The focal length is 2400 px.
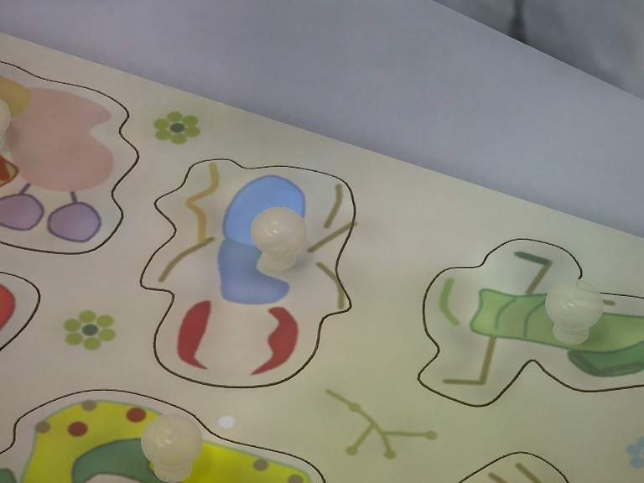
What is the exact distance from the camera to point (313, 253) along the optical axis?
1.801 ft

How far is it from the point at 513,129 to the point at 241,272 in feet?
0.285

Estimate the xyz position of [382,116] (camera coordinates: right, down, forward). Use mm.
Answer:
(15, -31, 592)

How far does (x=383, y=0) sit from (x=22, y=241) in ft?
0.423

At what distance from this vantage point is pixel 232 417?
1.685 feet

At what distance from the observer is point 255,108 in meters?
0.594

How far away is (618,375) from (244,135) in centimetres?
11.3

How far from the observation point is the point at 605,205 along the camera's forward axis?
571mm

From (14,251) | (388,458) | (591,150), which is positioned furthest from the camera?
(591,150)

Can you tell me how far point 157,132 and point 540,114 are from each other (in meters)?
0.095

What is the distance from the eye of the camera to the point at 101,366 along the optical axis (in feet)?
1.716

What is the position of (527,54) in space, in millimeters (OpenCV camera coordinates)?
(52, -48, 610)

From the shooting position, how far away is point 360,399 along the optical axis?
1.699 feet

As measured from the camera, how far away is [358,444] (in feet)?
1.669

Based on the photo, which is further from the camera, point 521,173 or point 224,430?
point 521,173

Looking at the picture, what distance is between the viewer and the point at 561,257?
1.804 ft

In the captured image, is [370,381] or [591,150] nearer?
[370,381]
